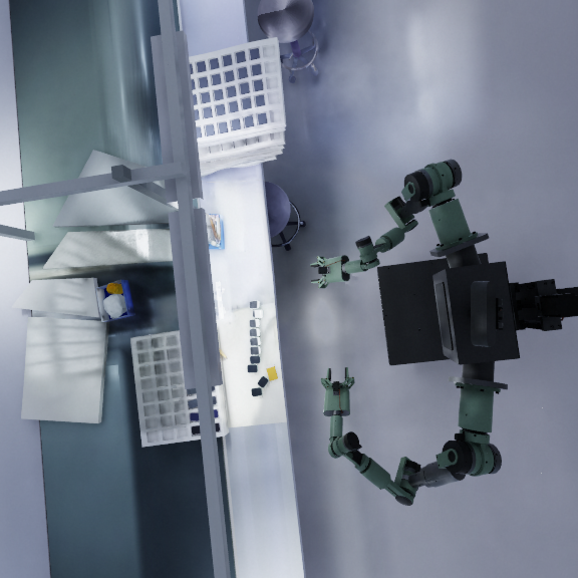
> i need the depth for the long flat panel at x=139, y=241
Around 1.69 m.
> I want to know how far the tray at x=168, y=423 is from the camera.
I'd estimate 1.59 m.
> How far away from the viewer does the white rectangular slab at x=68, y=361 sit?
Approximately 1.68 m.
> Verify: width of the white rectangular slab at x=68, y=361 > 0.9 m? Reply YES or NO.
NO
